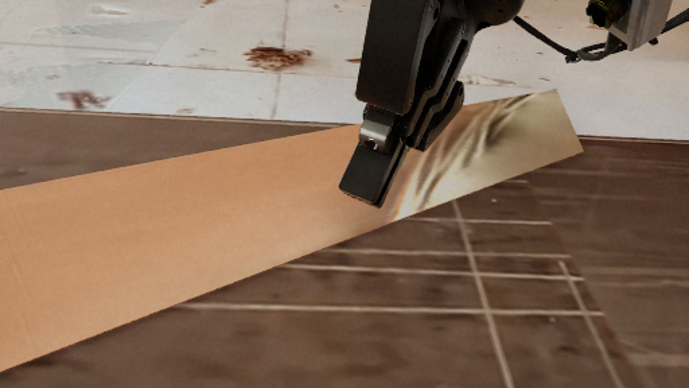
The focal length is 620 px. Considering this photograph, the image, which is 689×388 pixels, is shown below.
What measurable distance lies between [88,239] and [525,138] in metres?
0.296

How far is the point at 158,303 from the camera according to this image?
290 mm

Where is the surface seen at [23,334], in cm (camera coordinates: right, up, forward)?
(-13.9, -6.1, 26.9)

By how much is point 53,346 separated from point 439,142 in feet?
0.888

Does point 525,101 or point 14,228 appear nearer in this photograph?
point 14,228

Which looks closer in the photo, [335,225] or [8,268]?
[8,268]

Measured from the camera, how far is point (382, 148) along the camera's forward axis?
31.9cm

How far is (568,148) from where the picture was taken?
436mm

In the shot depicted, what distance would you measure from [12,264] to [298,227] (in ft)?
0.468

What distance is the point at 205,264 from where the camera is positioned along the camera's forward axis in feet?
1.028

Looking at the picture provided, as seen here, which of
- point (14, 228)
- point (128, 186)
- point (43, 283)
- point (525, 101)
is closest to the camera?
point (43, 283)

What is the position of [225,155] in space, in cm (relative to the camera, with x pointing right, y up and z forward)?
(-7.6, 2.4, 39.5)

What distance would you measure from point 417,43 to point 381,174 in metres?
0.070

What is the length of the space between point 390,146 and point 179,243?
4.79 inches

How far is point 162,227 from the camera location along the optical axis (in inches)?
13.16

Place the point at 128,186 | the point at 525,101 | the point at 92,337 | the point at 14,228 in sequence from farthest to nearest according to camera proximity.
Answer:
the point at 525,101 → the point at 128,186 → the point at 14,228 → the point at 92,337

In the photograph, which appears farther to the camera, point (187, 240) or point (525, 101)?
point (525, 101)

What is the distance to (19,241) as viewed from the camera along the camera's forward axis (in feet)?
1.038

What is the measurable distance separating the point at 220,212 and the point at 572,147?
251mm

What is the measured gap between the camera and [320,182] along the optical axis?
379 mm

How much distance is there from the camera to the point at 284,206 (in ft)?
1.171

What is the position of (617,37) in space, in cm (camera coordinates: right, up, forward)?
(17.1, 9.8, 39.1)

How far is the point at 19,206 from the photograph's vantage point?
33.8 cm
